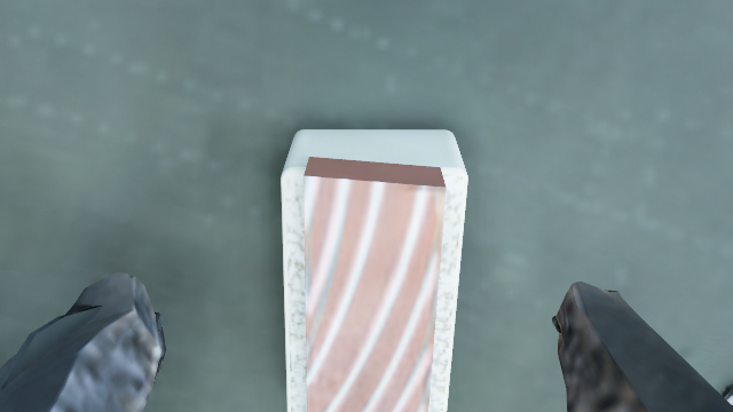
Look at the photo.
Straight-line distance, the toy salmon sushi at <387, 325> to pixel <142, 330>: 45 millimeters.
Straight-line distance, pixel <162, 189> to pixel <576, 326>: 95 millimeters.
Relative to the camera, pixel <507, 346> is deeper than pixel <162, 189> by 21 millimeters.
